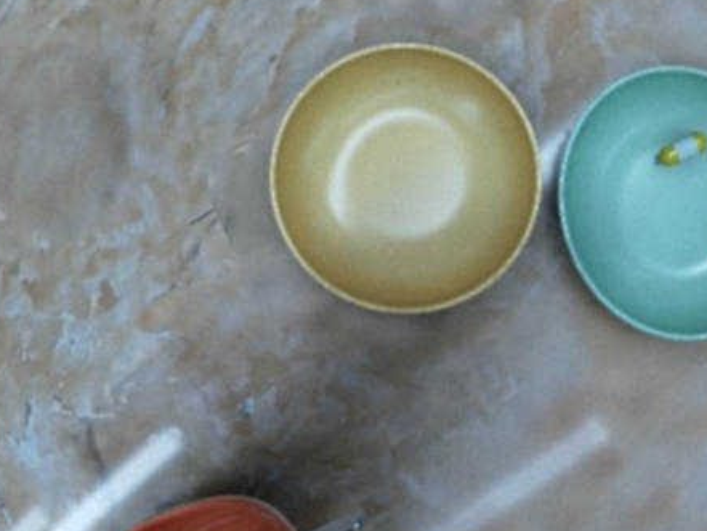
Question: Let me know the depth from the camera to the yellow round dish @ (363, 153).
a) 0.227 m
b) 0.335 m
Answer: a)

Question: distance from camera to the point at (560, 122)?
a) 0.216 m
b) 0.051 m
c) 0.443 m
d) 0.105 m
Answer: a)

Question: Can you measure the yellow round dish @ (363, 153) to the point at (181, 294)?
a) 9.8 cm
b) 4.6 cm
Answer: a)

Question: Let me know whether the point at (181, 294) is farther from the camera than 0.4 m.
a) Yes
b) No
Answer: b)

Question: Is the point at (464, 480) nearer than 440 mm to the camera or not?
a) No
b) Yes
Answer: b)

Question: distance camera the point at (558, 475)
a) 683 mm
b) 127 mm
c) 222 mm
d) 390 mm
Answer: c)

